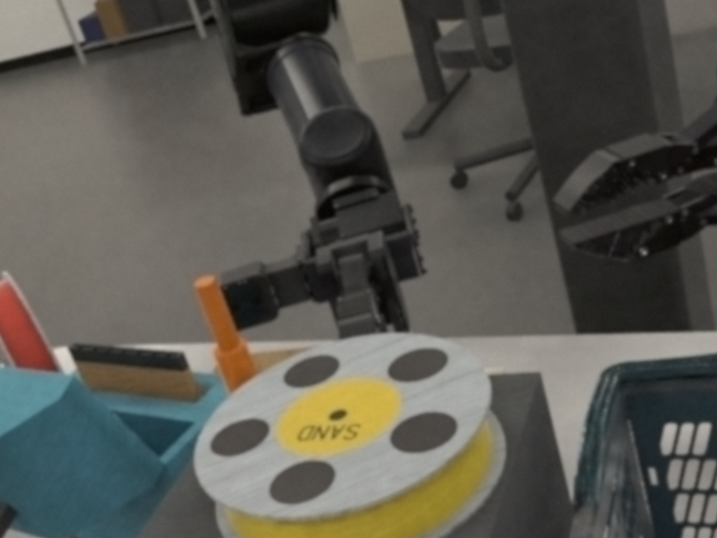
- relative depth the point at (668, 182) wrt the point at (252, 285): 41.8cm
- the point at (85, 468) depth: 70.5cm
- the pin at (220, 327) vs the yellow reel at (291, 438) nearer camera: the yellow reel
